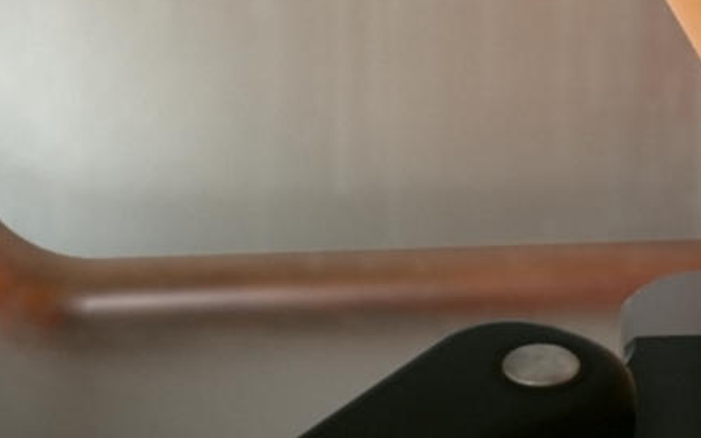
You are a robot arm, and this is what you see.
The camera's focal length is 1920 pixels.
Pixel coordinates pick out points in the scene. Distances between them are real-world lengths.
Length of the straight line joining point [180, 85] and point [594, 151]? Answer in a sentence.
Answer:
It comes to 0.078 meters.
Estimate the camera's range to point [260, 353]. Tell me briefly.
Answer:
Roughly 0.356 meters from the viewpoint.
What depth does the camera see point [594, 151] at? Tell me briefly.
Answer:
Around 0.359 meters.
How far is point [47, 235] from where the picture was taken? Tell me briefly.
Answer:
Around 0.354 meters.
